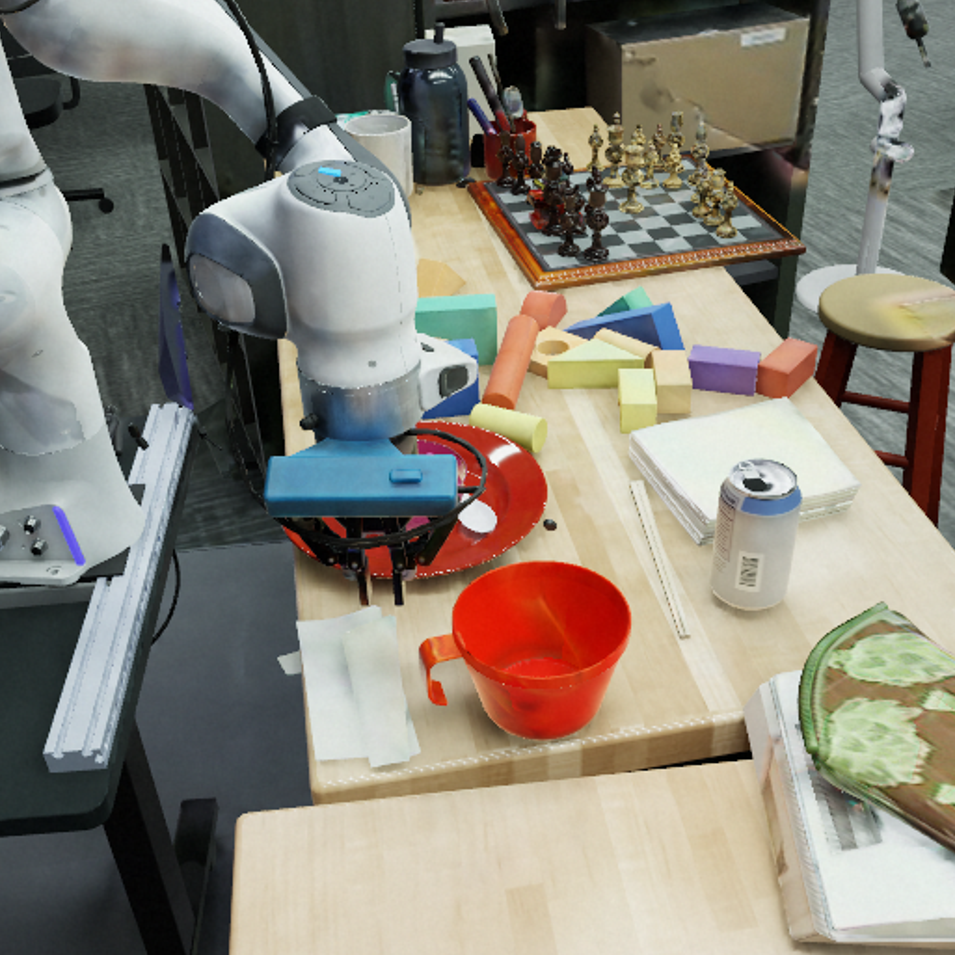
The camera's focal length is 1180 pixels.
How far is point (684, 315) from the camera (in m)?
1.458
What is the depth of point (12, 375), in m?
1.133
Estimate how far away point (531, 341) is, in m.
1.333
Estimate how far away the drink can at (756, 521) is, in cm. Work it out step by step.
Physical size ≈ 12.6 cm
Endpoints: (743, 608), (766, 459)
Apparent size = sqrt((766 - 743)^2 + (608 - 459)^2) = 151 px
Distance from the camera = focal length * physical size / apparent size = 1180 * 12.6 / 151 = 98.5 cm
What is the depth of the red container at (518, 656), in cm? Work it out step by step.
Physical size ≈ 13.5 cm
Endpoints: (493, 722), (556, 561)
Apparent size = sqrt((556 - 493)^2 + (722 - 561)^2) = 173 px
Distance from the camera = focal length * physical size / apparent size = 1180 * 13.5 / 173 = 92.1 cm
